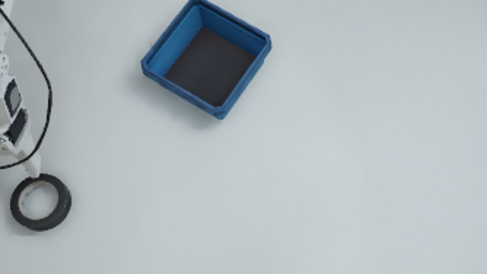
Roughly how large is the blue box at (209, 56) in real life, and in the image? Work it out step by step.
True size ≈ 11.6 cm
Opposite edges: (166, 28), (249, 83)
Apparent size = √((249 - 166)² + (83 - 28)²) = 100 px
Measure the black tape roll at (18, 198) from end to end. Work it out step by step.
True size ≈ 6.2 cm
Opposite edges: (20, 183), (60, 222)
Apparent size = √((60 - 20)² + (222 - 183)²) = 56 px
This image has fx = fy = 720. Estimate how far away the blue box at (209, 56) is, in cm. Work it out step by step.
Distance from the camera = focal length × true size / apparent size = 720 × 11.6 / 100 = 83.5 cm
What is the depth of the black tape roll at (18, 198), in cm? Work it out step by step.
Distance from the camera = focal length × true size / apparent size = 720 × 6.2 / 56 = 79.7 cm
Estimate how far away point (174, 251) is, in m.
0.772
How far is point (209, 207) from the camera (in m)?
0.793
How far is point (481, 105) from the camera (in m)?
0.862
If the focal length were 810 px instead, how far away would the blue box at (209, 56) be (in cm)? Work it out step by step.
Distance from the camera = focal length × true size / apparent size = 810 × 11.6 / 100 = 94.0 cm
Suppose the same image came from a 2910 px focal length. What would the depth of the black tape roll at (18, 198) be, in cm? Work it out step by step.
Distance from the camera = focal length × true size / apparent size = 2910 × 6.2 / 56 = 322.2 cm
